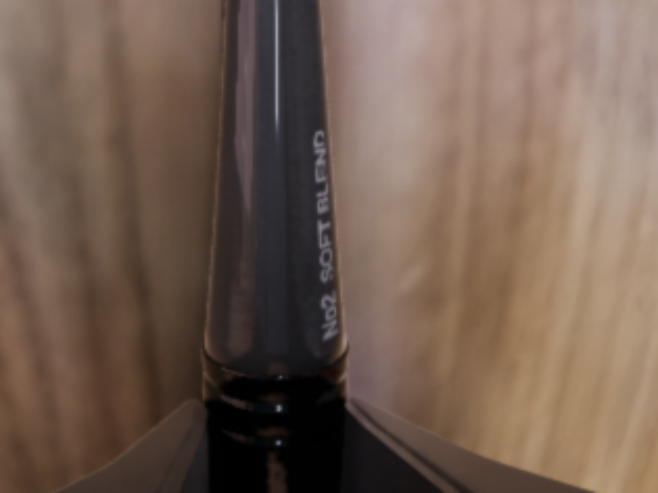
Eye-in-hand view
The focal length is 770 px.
Which sits further from the lens, the point at (222,153) or the point at (410,251)? Answer: The point at (410,251)
The point at (418,257) to the makeup brush at (291,489), how far? Answer: 3.6 centimetres
Distance of the point at (3,479) relative to the point at (550,118)? Answer: 9.0 centimetres
